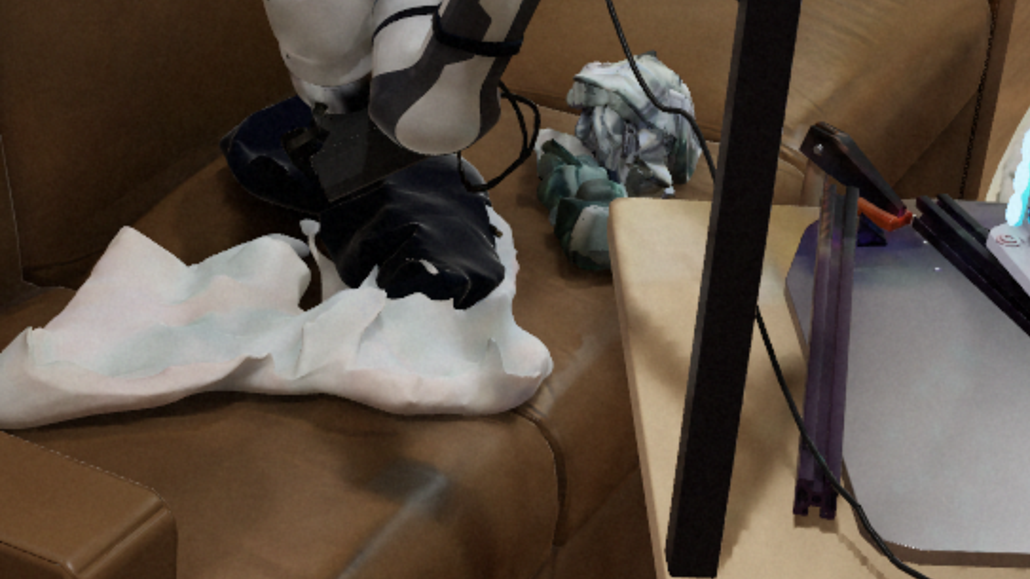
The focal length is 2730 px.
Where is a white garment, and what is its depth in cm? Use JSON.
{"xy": [148, 327], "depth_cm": 225.2}
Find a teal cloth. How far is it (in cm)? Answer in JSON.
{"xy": [581, 186], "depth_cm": 248.1}
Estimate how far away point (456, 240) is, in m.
2.31
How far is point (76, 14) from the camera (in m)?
2.44
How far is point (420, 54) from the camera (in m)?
2.02
